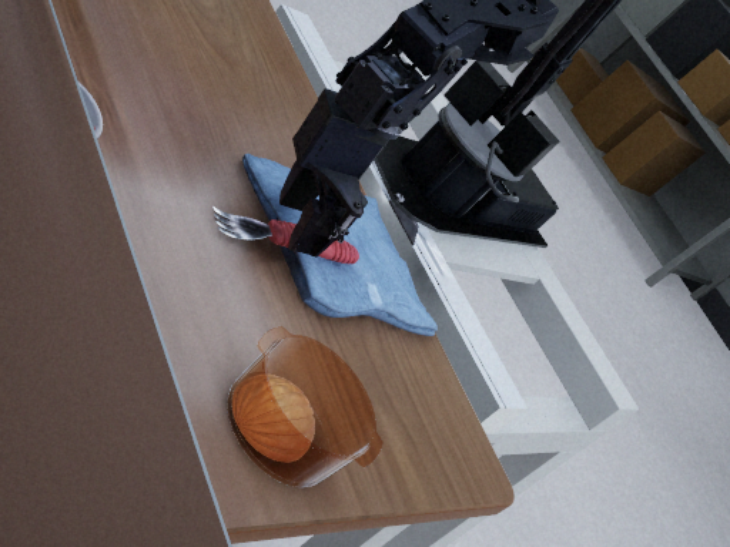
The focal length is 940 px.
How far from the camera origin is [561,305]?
38.53 inches

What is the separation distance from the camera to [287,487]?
0.539 m

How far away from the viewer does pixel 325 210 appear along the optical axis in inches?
24.29

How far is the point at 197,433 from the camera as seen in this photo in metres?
0.516

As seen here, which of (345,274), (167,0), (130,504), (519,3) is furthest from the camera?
(167,0)

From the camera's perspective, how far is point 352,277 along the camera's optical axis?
70.9cm

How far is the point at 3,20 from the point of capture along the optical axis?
0.438 m

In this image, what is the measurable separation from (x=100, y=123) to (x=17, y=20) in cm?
9.2

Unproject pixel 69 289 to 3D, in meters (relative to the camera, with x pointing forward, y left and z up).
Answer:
(0.360, 0.113, -0.006)

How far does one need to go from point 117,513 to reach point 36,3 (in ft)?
0.904

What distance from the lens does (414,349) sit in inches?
29.07

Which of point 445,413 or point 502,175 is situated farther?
point 502,175

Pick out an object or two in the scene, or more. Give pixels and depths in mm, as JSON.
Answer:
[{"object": "translucent bowl", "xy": [347, 415], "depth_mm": 584}, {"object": "fork", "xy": [277, 232], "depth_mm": 667}]

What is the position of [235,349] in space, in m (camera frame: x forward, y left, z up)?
(0.584, 0.080, -0.047)

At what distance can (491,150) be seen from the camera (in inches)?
34.09

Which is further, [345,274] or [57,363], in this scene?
[345,274]

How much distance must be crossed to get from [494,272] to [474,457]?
274 mm

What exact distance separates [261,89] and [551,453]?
1.513 feet
